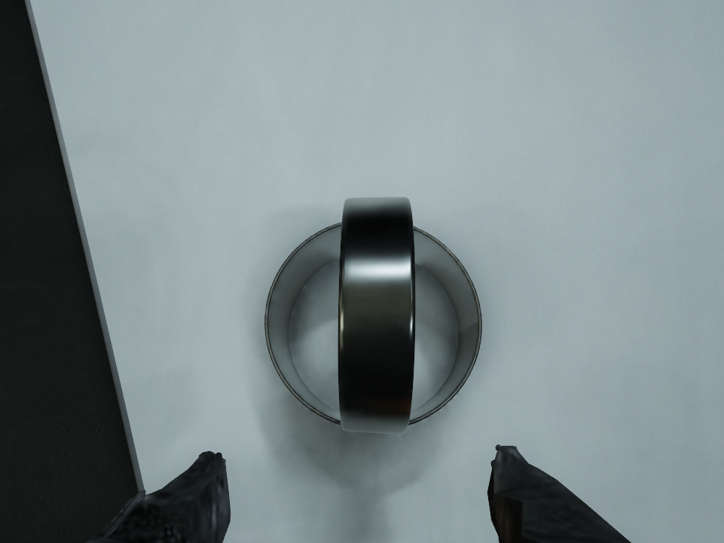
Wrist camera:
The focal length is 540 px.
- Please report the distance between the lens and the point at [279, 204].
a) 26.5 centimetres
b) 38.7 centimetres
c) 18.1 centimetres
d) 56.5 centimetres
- c) 18.1 centimetres
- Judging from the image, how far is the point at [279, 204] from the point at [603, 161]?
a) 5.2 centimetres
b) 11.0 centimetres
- b) 11.0 centimetres
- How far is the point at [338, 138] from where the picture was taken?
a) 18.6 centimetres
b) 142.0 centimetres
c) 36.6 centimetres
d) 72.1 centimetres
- a) 18.6 centimetres
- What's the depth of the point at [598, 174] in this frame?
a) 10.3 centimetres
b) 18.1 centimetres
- b) 18.1 centimetres
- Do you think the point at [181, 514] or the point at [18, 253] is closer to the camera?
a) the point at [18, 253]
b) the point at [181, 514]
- b) the point at [181, 514]
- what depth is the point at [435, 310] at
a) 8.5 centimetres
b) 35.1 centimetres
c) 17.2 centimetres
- c) 17.2 centimetres
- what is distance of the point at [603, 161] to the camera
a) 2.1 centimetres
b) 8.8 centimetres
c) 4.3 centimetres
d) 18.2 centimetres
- d) 18.2 centimetres
